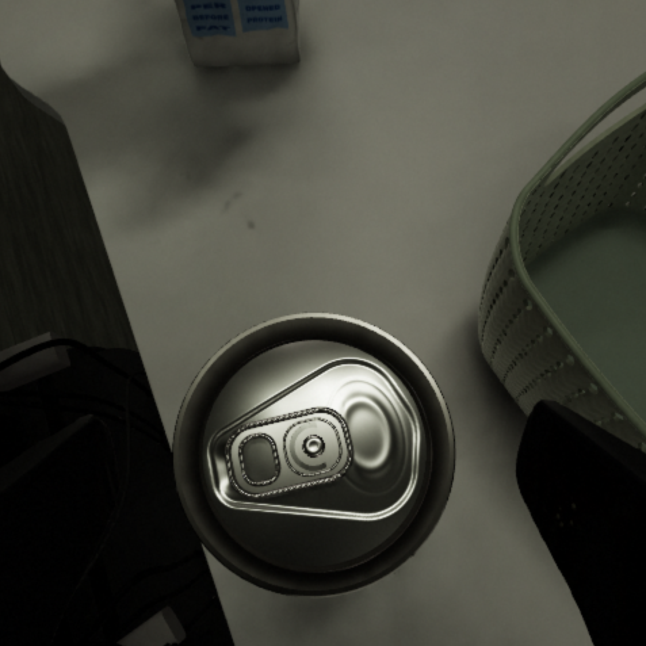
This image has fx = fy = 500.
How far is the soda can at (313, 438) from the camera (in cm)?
9.3
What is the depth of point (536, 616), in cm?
22.1
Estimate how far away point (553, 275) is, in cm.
25.6
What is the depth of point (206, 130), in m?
0.283
